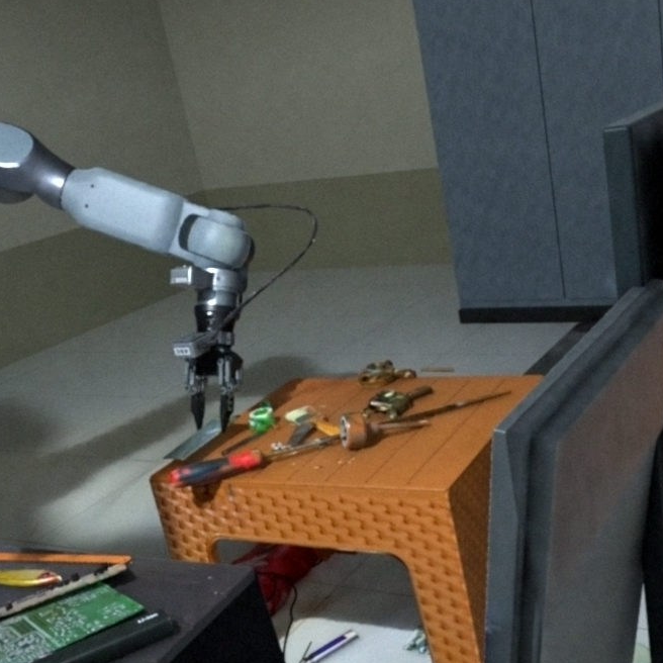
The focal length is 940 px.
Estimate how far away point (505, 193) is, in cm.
302.3
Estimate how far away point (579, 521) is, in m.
0.841
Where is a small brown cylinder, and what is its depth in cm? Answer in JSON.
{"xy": [350, 439], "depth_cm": 135.2}
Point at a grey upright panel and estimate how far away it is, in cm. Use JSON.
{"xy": [595, 433], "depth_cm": 82.8}
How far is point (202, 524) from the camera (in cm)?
140.3
